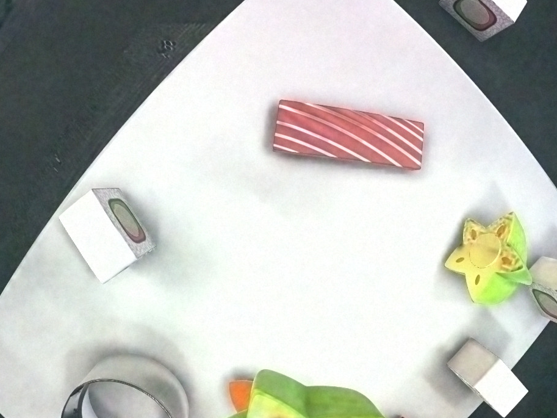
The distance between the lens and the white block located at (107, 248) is 15.6 centimetres.
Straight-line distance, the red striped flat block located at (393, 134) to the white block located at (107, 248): 14.3 centimetres.
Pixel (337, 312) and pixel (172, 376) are 9.6 centimetres apart.
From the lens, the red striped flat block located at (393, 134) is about 18.7 centimetres away.
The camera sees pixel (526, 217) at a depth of 20.7 centimetres.
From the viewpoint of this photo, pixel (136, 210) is 19.4 centimetres away.
